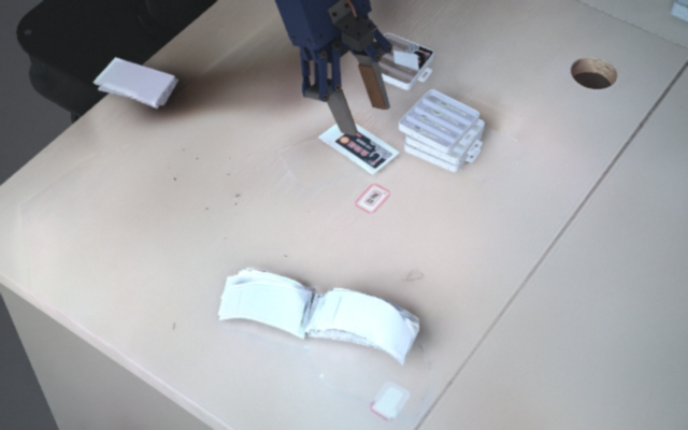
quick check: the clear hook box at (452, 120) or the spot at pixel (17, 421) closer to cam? The clear hook box at (452, 120).
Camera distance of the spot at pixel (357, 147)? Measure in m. 1.23 m.
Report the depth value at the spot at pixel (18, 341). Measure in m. 1.95 m.
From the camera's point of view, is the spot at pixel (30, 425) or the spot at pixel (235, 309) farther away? The spot at pixel (30, 425).
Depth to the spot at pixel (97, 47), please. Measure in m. 1.85 m.
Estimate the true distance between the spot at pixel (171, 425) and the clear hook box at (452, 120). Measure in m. 0.44 m.
